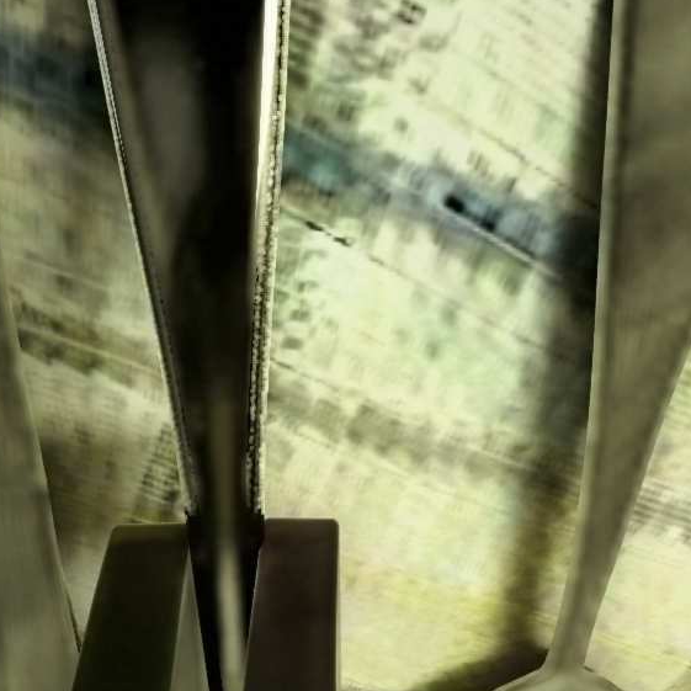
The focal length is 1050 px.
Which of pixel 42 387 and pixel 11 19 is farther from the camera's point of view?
pixel 42 387

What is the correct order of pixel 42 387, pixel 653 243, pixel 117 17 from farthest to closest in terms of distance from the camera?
pixel 42 387 > pixel 653 243 > pixel 117 17

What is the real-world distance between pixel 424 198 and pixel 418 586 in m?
0.060

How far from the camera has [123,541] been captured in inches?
3.53

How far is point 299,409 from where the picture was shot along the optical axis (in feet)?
0.380

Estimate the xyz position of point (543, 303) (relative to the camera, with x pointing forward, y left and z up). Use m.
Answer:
(0.105, -0.020, 0.004)

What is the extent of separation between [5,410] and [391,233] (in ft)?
0.137

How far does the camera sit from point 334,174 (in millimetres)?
95

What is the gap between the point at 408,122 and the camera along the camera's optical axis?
9.2cm

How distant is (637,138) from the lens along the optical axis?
8.8cm

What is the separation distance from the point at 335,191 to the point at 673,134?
29 millimetres

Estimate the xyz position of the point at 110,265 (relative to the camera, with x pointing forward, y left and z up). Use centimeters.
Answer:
(10.3, 2.3, 0.8)

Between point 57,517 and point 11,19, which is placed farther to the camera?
point 57,517

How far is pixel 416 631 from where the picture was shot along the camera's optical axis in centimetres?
14.4

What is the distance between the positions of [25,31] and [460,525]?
0.247ft

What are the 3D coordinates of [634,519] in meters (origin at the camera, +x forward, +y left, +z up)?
(0.126, -0.035, -0.021)

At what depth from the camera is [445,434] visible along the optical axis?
0.118 meters

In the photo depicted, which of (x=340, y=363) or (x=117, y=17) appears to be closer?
(x=117, y=17)

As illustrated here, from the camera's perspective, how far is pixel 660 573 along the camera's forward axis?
13.3 centimetres

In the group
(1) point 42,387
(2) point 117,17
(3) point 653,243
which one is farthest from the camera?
(1) point 42,387

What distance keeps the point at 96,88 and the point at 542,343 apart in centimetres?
5.0

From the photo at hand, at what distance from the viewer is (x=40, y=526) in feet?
0.382

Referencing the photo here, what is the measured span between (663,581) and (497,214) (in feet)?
0.201
